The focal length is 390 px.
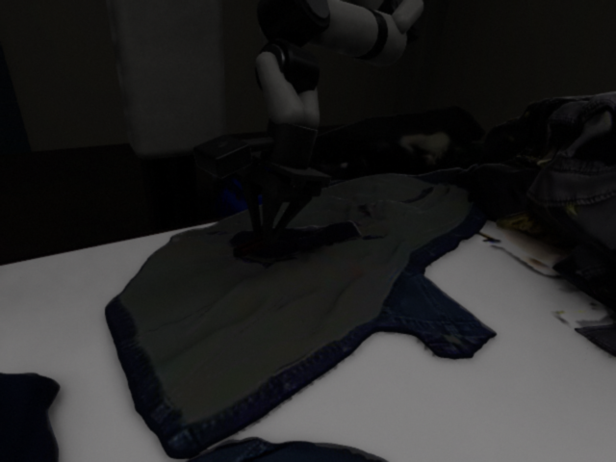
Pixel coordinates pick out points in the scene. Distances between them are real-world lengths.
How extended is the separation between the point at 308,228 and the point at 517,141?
55.4 cm

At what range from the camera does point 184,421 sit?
1.116 feet

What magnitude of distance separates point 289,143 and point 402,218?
0.34 metres

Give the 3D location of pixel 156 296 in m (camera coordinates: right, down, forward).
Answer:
(-0.187, 0.081, 0.477)

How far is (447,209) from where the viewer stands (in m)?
0.76

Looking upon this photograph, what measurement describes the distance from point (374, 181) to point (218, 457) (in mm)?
663

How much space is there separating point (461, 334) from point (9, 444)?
0.45 metres

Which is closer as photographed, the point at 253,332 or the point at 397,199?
the point at 253,332

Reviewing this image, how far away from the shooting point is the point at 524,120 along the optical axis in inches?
33.38

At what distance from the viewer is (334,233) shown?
620 mm

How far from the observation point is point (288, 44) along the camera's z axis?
1.324ft

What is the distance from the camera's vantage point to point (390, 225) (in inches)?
25.88

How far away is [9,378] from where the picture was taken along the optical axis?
33.2 centimetres

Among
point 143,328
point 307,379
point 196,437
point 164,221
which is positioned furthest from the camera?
point 164,221

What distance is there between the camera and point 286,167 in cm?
41.5

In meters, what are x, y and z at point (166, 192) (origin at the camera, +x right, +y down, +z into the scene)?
(-0.314, -0.086, 0.852)

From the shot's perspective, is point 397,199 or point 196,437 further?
point 397,199
